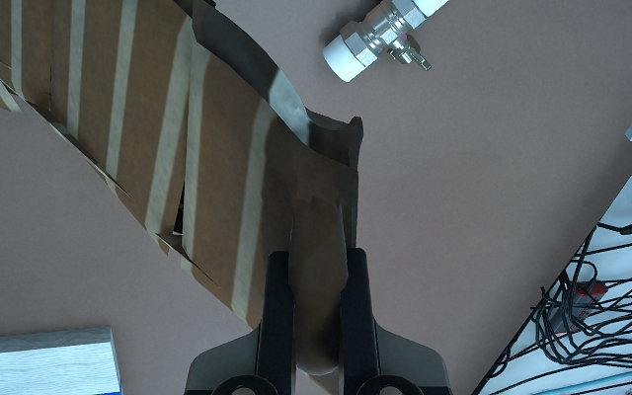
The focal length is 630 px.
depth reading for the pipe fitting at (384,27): 44.0 cm.
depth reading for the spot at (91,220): 56.3 cm.
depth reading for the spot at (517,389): 107.5 cm.
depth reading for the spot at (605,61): 54.5 cm.
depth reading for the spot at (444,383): 11.2 cm.
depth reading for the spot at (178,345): 74.0 cm.
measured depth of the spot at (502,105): 55.9 cm.
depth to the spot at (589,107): 58.3 cm.
